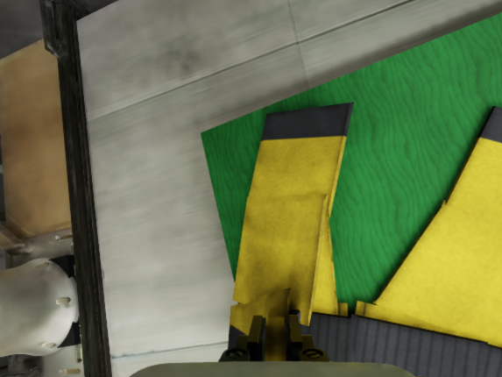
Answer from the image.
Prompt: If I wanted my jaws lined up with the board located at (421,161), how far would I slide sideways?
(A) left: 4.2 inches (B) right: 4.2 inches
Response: (B) right: 4.2 inches

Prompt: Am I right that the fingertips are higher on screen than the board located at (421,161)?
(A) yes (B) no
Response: (B) no

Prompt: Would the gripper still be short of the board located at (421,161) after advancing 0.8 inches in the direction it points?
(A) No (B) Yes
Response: (B) Yes

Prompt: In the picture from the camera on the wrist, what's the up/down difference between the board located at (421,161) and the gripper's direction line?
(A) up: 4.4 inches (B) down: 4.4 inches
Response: (A) up: 4.4 inches

